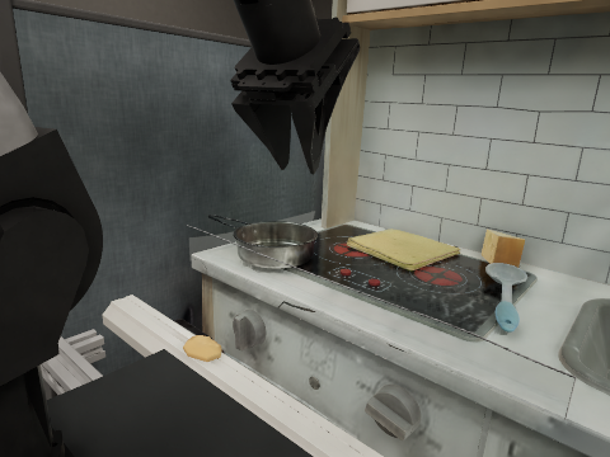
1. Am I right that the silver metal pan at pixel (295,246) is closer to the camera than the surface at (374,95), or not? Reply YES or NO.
YES
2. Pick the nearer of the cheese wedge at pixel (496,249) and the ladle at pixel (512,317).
The ladle, it seems.
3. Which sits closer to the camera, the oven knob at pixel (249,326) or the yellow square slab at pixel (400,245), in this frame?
The oven knob, I think.
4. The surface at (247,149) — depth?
Looks like 642 millimeters.
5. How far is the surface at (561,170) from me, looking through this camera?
Maybe 477 millimeters.
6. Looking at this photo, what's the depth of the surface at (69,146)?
The surface at (69,146) sits about 455 millimeters away.
